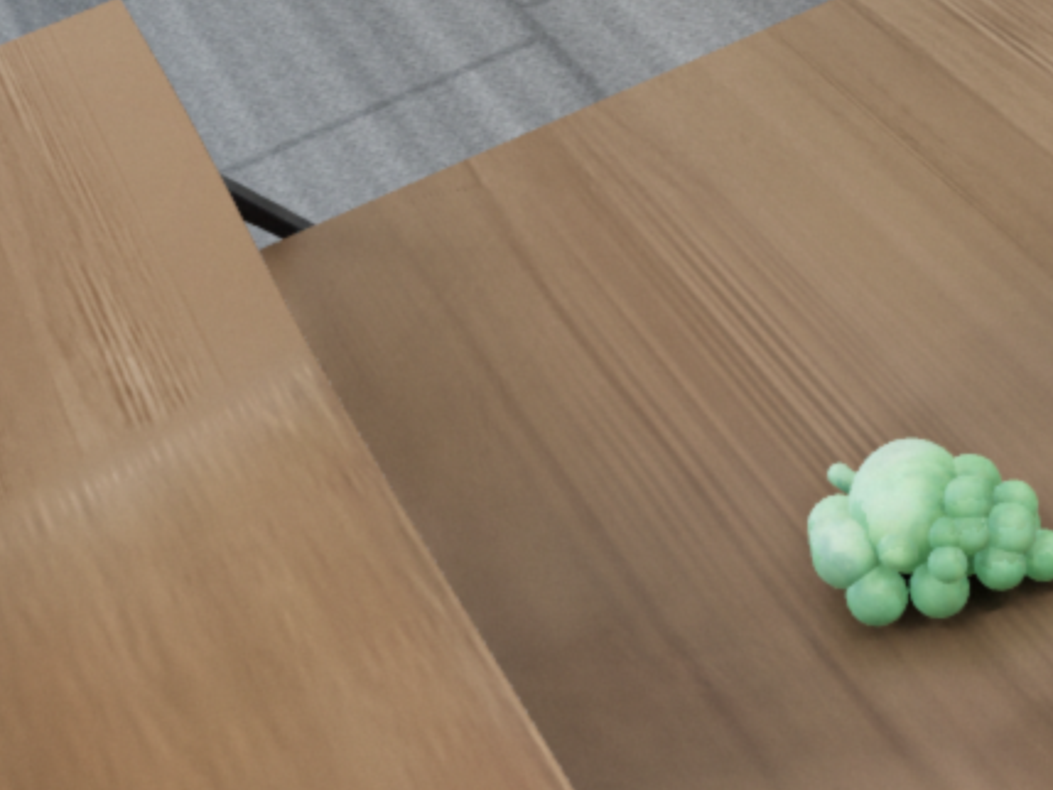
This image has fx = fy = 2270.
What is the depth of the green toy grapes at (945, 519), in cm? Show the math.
Actual span ≈ 7.0 cm
Edges: (815, 566), (1033, 488)
Apparent span = √((1033 − 815)² + (566 − 488)²) = 232 px
Depth = focal length × actual span / apparent span = 2270 × 7.0 / 232 = 68.5 cm
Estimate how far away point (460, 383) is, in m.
0.836
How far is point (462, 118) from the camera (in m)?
2.407
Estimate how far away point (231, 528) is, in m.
0.594
